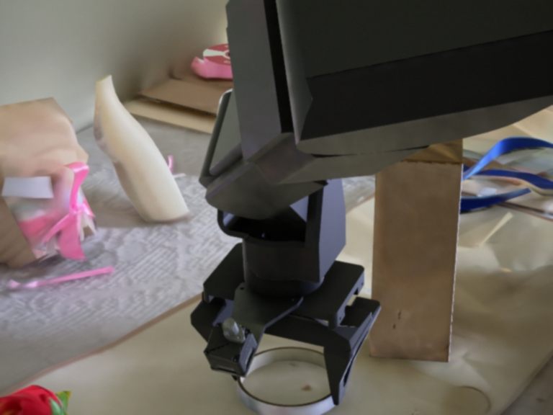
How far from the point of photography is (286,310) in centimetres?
80.4

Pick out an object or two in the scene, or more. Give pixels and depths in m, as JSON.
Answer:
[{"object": "pink ribbon strand", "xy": [83, 274], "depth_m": 1.063}]

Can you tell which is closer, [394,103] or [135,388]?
[394,103]

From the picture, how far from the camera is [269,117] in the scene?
55.5cm

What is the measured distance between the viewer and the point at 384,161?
58.2 cm

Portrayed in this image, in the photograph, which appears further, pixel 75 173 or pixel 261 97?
pixel 75 173

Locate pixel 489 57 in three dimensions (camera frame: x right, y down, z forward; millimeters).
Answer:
(82, -58, 453)

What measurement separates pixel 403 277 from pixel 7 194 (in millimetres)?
354

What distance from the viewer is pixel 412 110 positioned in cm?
47.2

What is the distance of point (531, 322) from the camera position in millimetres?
987

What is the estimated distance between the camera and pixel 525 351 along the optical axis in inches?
37.27

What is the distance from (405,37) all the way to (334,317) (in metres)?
0.38

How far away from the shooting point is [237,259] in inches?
34.17

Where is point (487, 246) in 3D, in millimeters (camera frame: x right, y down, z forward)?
(197, 37, 1107)

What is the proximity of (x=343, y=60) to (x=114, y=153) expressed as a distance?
690 mm

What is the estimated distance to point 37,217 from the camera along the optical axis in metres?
1.05

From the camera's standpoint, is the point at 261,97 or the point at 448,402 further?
the point at 448,402

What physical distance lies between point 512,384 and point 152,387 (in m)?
0.28
